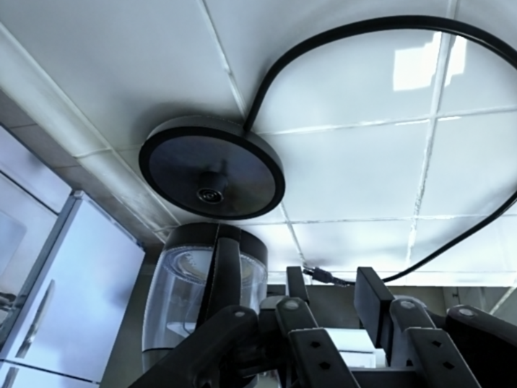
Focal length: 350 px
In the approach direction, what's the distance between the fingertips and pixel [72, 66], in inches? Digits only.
5.9
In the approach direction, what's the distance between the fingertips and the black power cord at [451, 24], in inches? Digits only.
2.6
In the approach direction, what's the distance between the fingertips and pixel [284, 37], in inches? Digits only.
4.3
